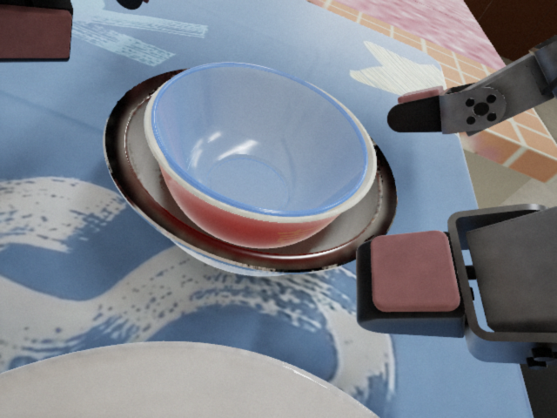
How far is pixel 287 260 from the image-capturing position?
11.5cm

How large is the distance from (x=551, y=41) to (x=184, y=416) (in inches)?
8.56

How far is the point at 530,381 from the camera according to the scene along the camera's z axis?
1.880ft

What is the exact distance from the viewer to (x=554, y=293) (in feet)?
0.228

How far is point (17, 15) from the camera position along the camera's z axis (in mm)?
100

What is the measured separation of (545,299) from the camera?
70 millimetres

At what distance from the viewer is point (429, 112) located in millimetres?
166

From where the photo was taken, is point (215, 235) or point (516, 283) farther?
point (215, 235)

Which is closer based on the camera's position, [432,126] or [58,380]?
[58,380]

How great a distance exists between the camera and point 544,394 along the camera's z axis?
0.565m

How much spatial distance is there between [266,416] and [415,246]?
2.38 inches

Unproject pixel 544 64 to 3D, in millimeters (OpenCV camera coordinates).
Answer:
(109, -59, 131)

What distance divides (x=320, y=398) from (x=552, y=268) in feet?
0.206

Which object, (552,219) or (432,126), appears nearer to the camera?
(552,219)

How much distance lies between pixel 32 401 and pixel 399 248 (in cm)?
9.5

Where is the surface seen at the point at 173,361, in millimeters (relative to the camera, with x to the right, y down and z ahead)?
(-26, 38, 79)

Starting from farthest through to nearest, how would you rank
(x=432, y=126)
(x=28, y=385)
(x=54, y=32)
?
(x=432, y=126) → (x=54, y=32) → (x=28, y=385)

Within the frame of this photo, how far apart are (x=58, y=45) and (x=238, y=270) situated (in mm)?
107

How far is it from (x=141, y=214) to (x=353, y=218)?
0.109 metres

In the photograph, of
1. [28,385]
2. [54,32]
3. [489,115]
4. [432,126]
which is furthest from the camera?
[432,126]

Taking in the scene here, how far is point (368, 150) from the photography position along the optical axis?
155 millimetres

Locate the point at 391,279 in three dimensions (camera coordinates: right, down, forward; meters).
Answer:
(0.030, 0.019, 0.085)

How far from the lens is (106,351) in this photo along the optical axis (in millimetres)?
74
